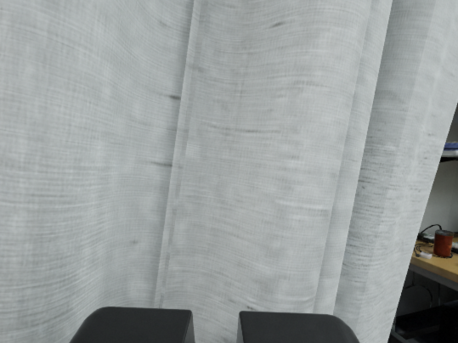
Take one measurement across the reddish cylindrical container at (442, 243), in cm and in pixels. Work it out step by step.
Physical size ≈ 15.9 cm
Edges: (440, 256), (445, 230)
Apparent size = √((445 − 440)² + (256 − 230)²) = 26 px
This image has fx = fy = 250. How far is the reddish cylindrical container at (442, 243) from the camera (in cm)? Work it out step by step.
Distance from the camera = focal length × physical size / apparent size = 250 × 15.9 / 26 = 152.9 cm
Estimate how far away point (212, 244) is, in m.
0.147
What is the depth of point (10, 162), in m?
0.081
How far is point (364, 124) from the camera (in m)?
0.147
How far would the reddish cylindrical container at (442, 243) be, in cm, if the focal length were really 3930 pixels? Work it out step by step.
Distance from the camera = focal length × physical size / apparent size = 3930 × 15.9 / 26 = 2403.3 cm
